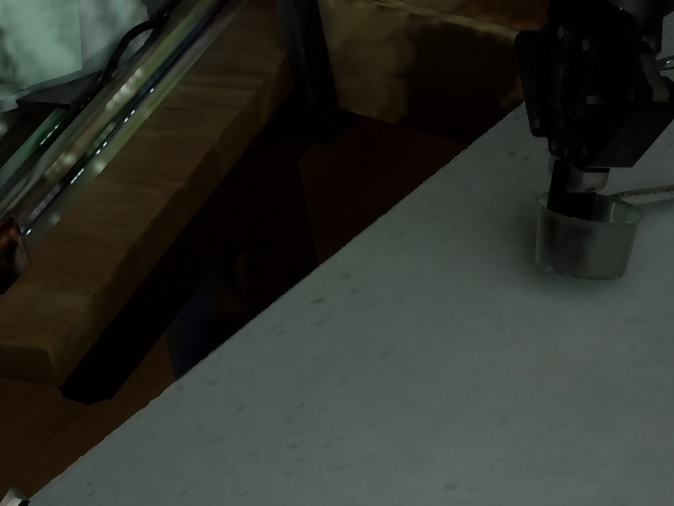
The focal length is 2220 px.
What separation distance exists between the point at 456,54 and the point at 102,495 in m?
0.580

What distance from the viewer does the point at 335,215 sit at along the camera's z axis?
2932 mm

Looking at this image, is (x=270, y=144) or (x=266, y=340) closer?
(x=266, y=340)

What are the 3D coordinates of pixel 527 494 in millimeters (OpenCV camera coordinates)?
(88, 112, 1030)

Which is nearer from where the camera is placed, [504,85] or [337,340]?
[337,340]

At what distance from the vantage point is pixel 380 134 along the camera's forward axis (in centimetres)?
308.0

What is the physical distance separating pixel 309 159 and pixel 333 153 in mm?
34

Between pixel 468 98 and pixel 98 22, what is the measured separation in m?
0.270

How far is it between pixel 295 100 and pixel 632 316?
61.7 centimetres

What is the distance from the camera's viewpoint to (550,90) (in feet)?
3.691

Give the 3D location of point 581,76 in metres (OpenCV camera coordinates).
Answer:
(0.121, -0.087, 1.098)

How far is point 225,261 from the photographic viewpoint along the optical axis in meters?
1.651

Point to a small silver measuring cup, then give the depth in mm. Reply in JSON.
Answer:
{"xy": [566, 248], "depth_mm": 1126}

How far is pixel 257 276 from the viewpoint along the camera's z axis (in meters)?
1.688

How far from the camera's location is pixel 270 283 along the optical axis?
1.710 metres

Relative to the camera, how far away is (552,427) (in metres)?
1.066

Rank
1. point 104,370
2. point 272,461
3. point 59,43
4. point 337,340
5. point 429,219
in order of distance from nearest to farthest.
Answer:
1. point 272,461
2. point 337,340
3. point 429,219
4. point 104,370
5. point 59,43

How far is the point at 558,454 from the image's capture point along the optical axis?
1049 millimetres
